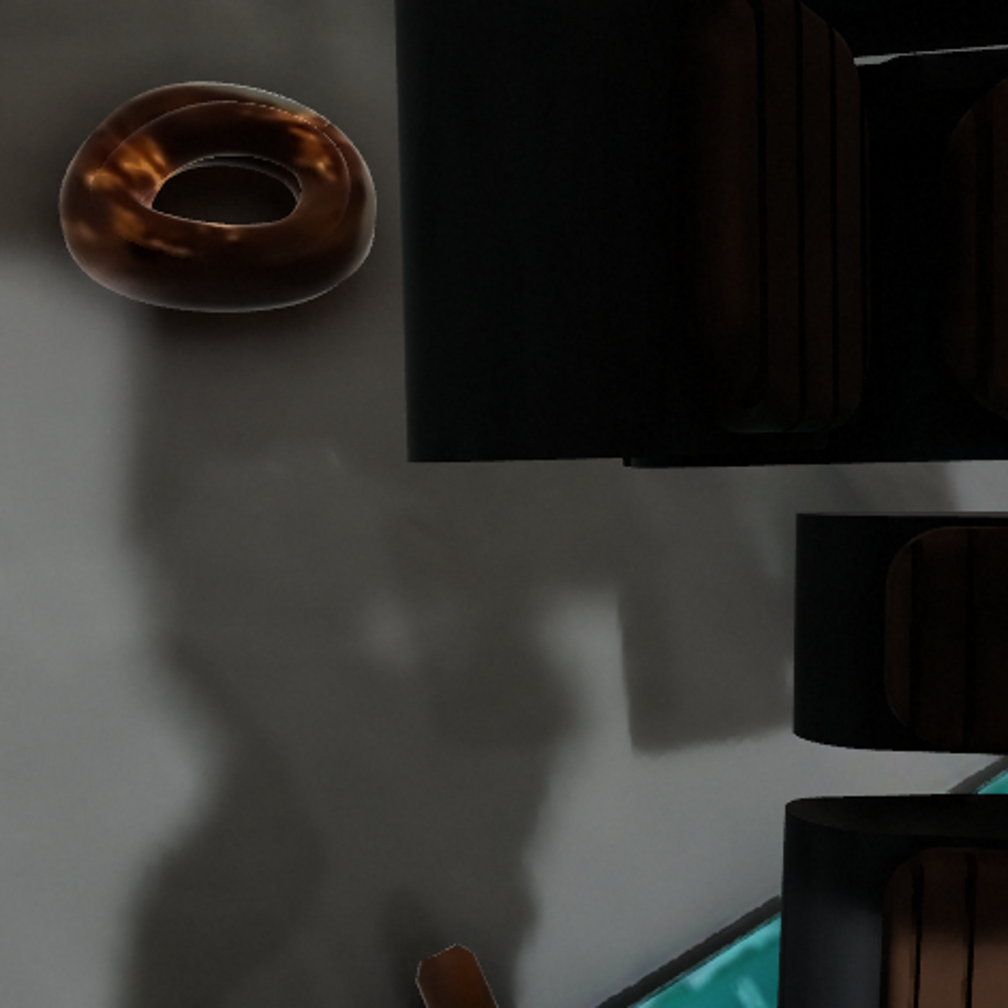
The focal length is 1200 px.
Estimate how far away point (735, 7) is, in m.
0.044
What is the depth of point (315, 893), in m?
0.128
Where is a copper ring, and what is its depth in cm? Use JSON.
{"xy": [114, 178], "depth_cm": 14.7}
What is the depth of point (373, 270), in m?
0.176
